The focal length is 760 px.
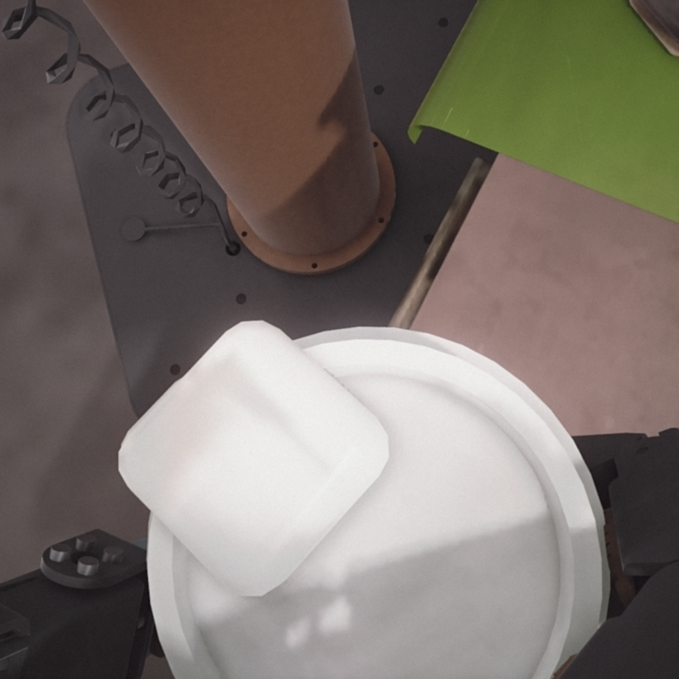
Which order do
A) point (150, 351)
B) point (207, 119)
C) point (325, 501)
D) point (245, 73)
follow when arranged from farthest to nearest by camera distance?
point (150, 351) → point (207, 119) → point (245, 73) → point (325, 501)

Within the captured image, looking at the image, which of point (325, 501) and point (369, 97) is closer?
point (325, 501)

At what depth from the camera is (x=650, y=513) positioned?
4.89 inches

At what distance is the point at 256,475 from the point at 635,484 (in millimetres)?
68

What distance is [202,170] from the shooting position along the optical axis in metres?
0.880

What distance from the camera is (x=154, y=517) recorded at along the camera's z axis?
12.6 centimetres

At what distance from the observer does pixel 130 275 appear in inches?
34.21

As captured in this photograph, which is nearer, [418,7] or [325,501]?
[325,501]

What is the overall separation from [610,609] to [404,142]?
75.2cm

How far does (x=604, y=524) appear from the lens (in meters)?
0.132

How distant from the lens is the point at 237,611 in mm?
127

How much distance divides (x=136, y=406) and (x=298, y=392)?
758mm

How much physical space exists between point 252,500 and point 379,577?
0.026 m

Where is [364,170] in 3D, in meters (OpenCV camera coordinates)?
(0.023, -0.159, 0.715)

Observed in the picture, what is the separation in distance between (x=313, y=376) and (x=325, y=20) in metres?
0.402

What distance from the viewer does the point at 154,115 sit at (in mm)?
900

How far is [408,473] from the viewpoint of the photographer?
0.127 metres

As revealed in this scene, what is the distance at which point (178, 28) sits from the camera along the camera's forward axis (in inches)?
15.87

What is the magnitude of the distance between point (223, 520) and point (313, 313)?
721mm

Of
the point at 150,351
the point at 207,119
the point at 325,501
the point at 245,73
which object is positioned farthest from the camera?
the point at 150,351

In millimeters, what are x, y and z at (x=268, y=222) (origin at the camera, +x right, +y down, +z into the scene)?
(-68, -112, 728)

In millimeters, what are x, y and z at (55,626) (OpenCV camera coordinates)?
(-50, 50, 132)

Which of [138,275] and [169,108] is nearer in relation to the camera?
[169,108]
